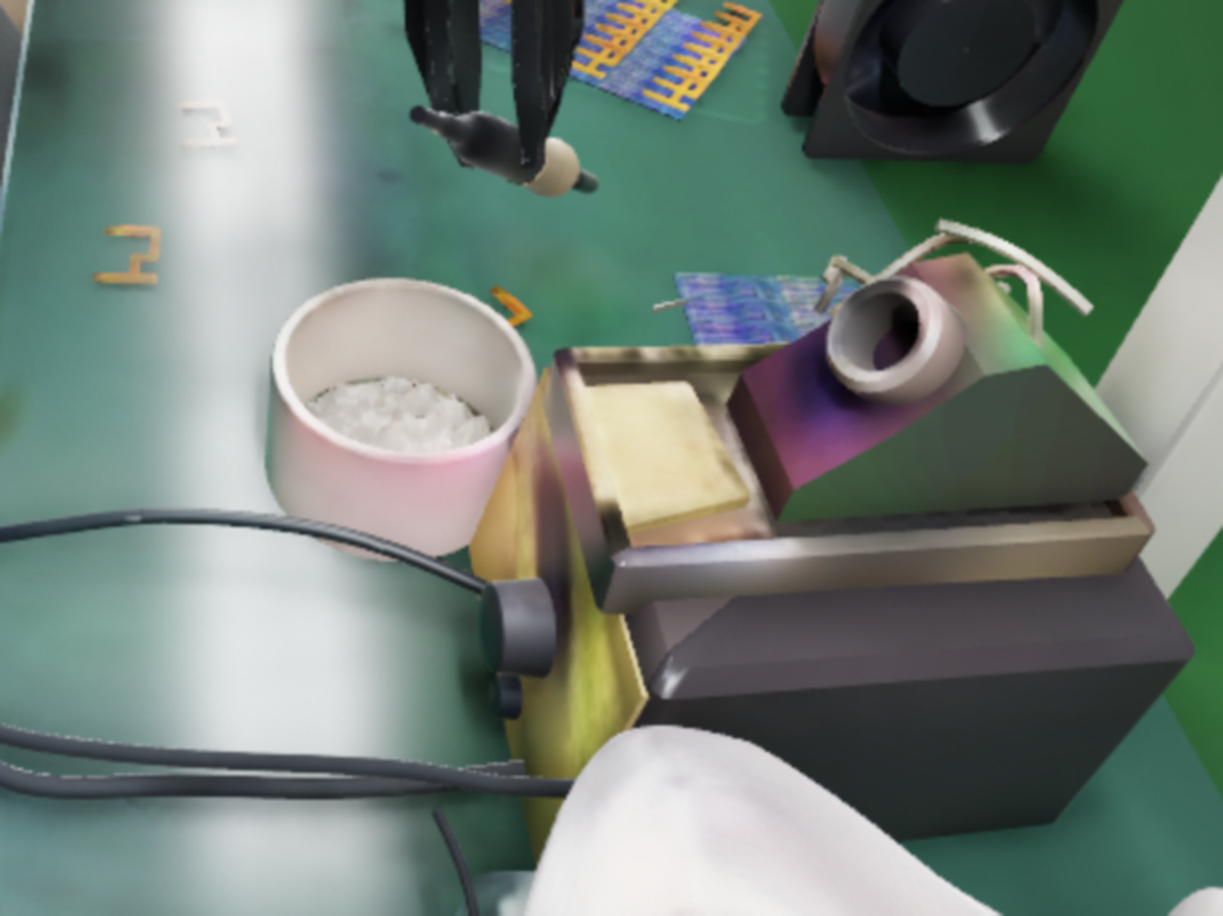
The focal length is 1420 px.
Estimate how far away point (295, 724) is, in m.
0.42
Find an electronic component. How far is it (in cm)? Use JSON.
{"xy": [626, 62], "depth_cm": 71.3}
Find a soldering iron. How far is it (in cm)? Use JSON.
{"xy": [496, 146], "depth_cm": 39.1}
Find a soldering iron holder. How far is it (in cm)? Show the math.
Position in the image: (972, 451)
Edge pixels: (550, 435), (1095, 391)
Size in the image = √((1095 - 550)² + (435 - 391)²) = 547 px
Actual size ≈ 13.5 cm
Depth = focal length · actual size / size in the image = 1420 · 13.5 / 547 = 35.0 cm
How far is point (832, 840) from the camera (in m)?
0.29
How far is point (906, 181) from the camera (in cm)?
67.5
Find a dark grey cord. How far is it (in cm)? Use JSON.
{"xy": [78, 745], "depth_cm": 37.6}
